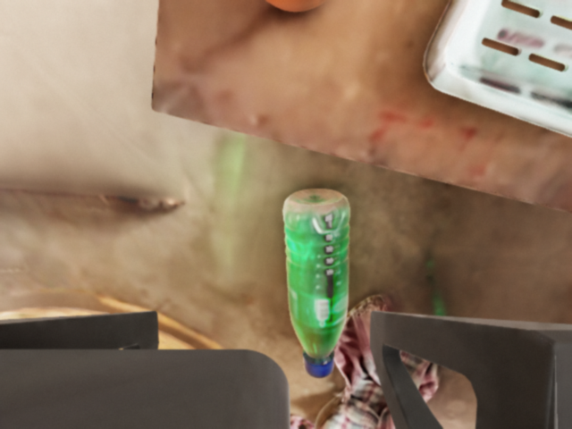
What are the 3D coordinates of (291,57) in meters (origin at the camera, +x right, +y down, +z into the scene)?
(0.003, -0.085, 0.168)

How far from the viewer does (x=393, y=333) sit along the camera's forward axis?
0.092m

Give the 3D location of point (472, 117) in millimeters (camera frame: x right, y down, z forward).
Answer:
(100, -52, 166)

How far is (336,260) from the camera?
0.783 feet

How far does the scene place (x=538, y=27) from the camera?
0.146 metres

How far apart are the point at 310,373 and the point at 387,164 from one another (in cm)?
21.7

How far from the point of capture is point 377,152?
0.589 feet

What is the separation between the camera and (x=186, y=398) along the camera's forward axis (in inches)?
1.22

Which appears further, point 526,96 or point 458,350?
point 526,96

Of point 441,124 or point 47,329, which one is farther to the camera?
point 441,124

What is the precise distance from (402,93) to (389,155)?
0.034 metres

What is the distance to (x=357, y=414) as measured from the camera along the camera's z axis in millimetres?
337

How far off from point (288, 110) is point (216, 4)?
6.5cm

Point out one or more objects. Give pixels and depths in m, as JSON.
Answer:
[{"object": "green plastic bottle", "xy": [328, 215], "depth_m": 0.223}]

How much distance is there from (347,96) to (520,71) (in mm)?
84

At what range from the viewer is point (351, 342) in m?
0.321

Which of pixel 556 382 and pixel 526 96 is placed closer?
pixel 556 382

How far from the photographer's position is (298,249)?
0.237 m
